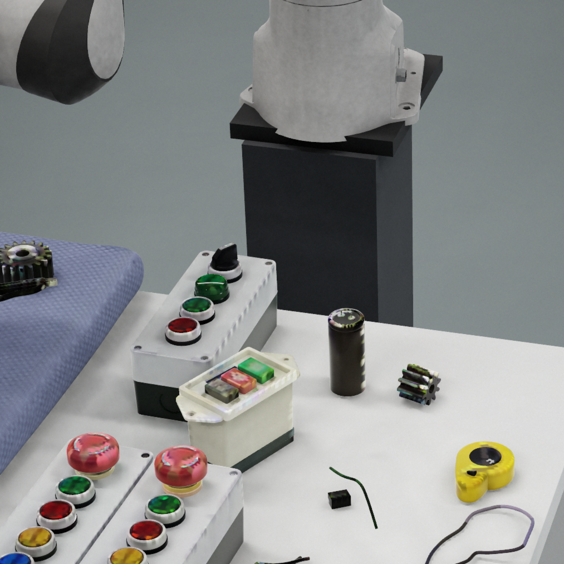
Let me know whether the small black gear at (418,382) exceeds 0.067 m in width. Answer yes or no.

No

